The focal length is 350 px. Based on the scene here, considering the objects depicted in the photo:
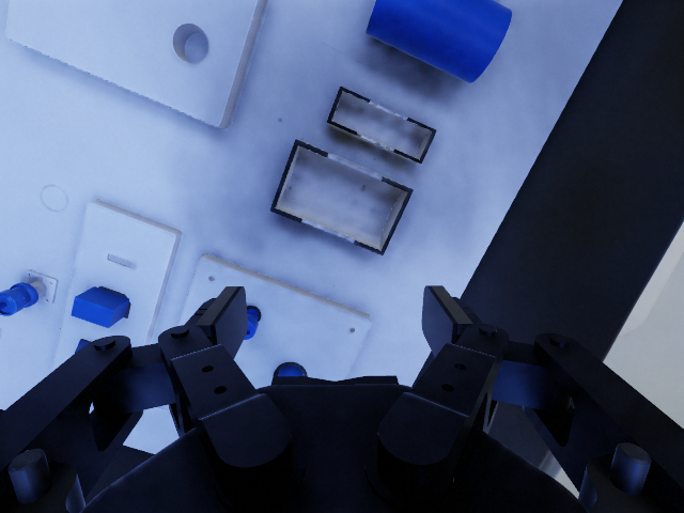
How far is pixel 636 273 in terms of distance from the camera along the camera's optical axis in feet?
0.766

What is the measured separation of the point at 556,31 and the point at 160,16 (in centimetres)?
19.7

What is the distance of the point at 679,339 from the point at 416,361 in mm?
1336

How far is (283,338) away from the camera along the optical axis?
219 millimetres

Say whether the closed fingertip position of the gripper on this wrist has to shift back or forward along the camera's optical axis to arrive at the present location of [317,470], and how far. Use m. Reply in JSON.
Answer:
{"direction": "back", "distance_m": 0.092}

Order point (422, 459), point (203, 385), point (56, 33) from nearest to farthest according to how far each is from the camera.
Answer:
point (422, 459)
point (203, 385)
point (56, 33)

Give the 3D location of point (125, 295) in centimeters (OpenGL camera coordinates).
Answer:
(-12.9, -2.3, -20.9)

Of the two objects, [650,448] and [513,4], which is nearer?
[650,448]

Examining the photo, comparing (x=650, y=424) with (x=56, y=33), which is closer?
(x=650, y=424)

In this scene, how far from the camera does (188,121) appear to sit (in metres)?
0.191

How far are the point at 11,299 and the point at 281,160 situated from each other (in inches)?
6.45

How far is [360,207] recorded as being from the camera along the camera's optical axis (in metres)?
0.206

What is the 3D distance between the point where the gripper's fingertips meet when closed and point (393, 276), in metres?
0.075

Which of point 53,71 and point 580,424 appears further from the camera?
point 53,71

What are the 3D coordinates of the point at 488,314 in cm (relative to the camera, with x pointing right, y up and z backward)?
(9.8, -3.9, -23.5)

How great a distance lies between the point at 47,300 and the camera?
0.217 m

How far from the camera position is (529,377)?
0.100m

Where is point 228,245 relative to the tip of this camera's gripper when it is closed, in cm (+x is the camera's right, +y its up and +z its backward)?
(-6.5, 2.8, -5.7)

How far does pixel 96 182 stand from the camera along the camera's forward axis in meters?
0.199

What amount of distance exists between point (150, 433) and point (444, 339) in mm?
233

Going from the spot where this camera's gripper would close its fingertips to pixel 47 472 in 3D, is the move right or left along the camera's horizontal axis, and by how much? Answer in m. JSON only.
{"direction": "left", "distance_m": 0.051}

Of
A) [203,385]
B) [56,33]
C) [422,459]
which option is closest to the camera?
[422,459]

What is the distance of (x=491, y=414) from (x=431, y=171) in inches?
5.43

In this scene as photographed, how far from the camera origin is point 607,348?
248 millimetres

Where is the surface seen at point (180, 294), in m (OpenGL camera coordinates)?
(-0.101, -0.024, -0.219)

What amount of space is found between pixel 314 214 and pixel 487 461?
154 mm

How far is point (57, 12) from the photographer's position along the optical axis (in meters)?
0.164
